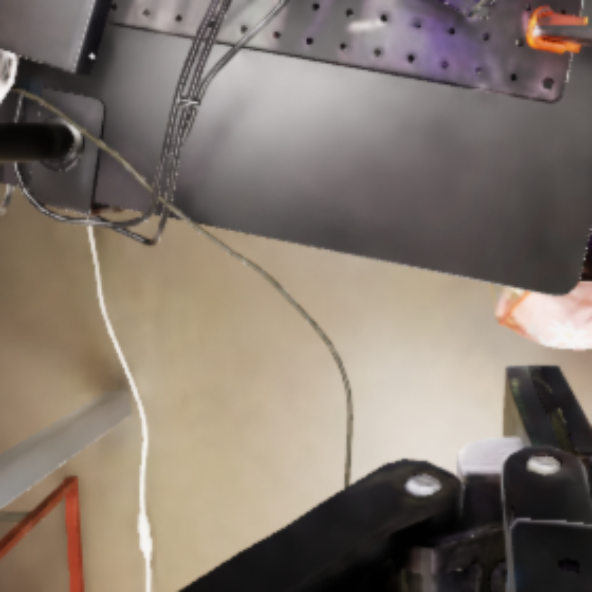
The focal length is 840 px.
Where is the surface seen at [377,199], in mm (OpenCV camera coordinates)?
(62, -73, 630)

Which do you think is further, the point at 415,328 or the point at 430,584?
the point at 415,328

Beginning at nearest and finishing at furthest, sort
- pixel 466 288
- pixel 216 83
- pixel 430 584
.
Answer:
pixel 430 584 < pixel 216 83 < pixel 466 288

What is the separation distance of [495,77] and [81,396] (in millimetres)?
1468

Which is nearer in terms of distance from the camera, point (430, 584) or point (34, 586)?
point (430, 584)

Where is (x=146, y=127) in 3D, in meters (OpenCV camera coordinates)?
(-0.115, -0.131, 0.656)

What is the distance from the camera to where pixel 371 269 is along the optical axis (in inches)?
67.57

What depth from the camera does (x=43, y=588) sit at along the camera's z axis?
1.95 m

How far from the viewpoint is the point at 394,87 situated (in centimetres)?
61.5

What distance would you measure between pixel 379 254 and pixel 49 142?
25.4 centimetres

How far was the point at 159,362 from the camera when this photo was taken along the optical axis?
1.83 meters

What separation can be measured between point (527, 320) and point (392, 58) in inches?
37.42

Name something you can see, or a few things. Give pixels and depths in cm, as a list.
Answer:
- laundry bag (574,328): 139.2 cm

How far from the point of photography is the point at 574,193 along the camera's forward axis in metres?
0.60

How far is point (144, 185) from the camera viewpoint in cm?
63.8

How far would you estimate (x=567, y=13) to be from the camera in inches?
22.51

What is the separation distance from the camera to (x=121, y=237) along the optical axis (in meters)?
1.81

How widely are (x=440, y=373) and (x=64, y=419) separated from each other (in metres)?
0.73
